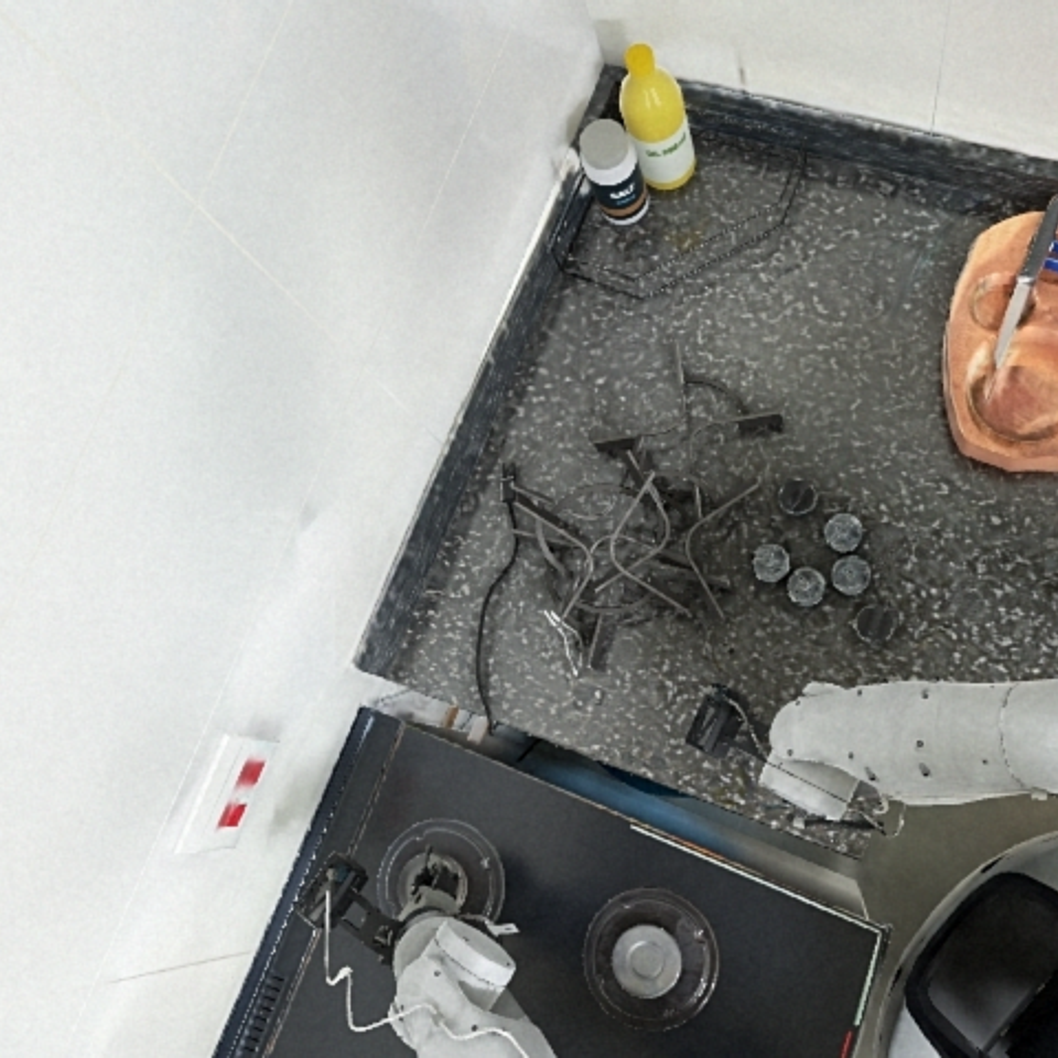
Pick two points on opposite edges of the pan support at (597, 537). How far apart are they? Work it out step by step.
Actual size ≈ 14.7 cm
Opposite edges: (586, 485), (615, 614)
Apparent size = √((615 - 586)² + (614 - 485)²) = 132 px
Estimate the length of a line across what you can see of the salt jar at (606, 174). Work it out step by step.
Actual size ≈ 6.1 cm
Opposite edges: (588, 182), (638, 161)
Apparent size = √((638 - 588)² + (182 - 161)²) = 54 px
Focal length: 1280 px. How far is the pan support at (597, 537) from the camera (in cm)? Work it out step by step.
Depth = focal length × actual size / apparent size = 1280 × 14.7 / 132 = 142.5 cm
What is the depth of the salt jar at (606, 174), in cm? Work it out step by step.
Depth = focal length × actual size / apparent size = 1280 × 6.1 / 54 = 144.6 cm
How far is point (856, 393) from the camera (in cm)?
146.7
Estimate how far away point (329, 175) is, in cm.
104.8
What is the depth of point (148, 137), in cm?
83.0
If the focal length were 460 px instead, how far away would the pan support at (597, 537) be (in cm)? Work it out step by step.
Depth = focal length × actual size / apparent size = 460 × 14.7 / 132 = 51.2 cm
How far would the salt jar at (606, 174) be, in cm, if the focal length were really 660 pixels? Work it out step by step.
Depth = focal length × actual size / apparent size = 660 × 6.1 / 54 = 74.6 cm
